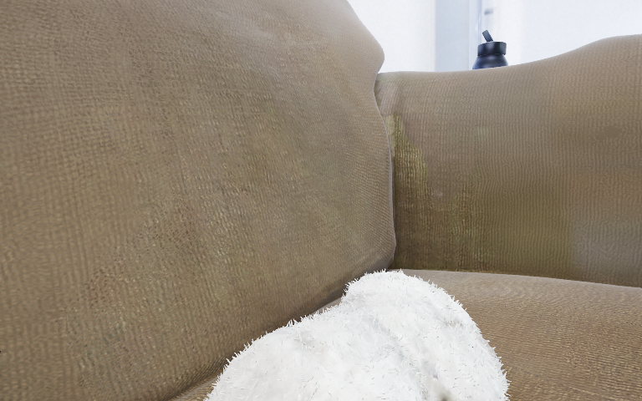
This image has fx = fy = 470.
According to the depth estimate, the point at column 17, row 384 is 26.2 cm from the camera.
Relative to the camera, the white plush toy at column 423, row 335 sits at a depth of 23.6 cm.
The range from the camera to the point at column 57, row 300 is 27.4 cm.
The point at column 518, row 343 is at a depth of 34.4 cm.
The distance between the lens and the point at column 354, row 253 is 52.7 cm.
